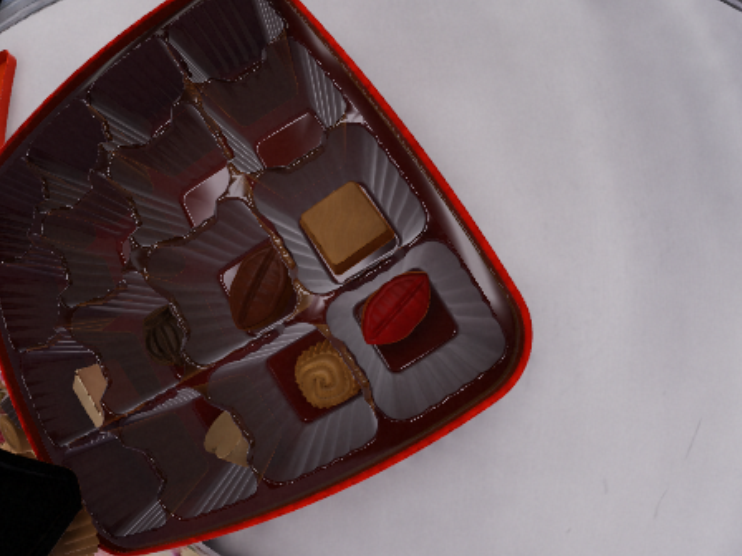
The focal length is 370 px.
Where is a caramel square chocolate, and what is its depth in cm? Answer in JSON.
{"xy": [342, 214], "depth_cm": 13.9}
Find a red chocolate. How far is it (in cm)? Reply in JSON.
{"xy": [396, 298], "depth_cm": 13.4}
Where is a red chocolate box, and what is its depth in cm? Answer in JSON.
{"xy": [423, 158], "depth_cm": 9.8}
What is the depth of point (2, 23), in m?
0.234
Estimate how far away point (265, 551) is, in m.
0.134
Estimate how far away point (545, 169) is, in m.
0.154
